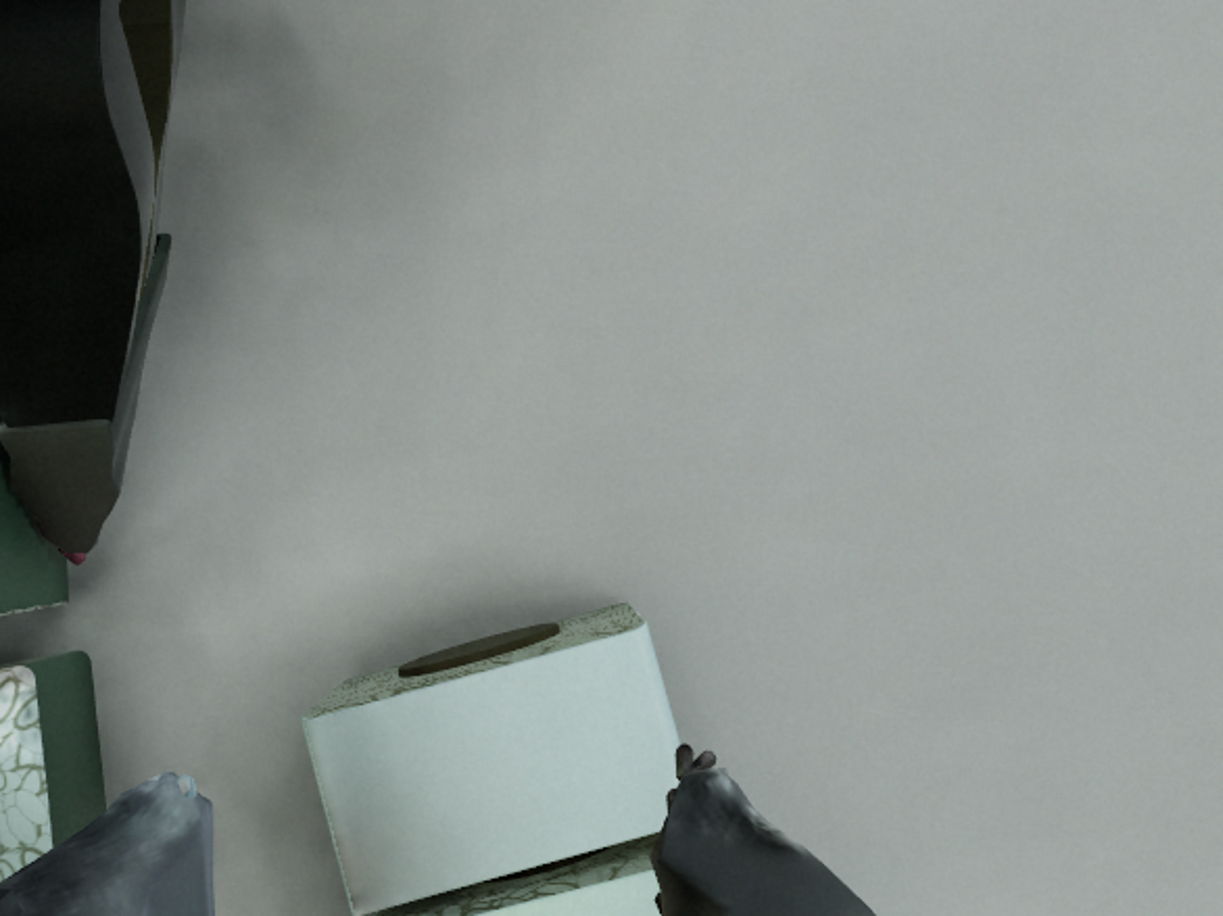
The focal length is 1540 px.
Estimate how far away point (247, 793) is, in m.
0.191
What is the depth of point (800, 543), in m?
0.193
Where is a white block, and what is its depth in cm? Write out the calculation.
Position in the image: (587, 770)
Edge pixels: (323, 804), (669, 707)
Apparent span = sqrt((669 - 323)**2 + (804 - 707)**2) = 359 px
Real span ~ 3.6 cm
Depth = focal length * real span / apparent span = 1540 * 3.6 / 359 = 15.4 cm
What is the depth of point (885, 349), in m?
0.194
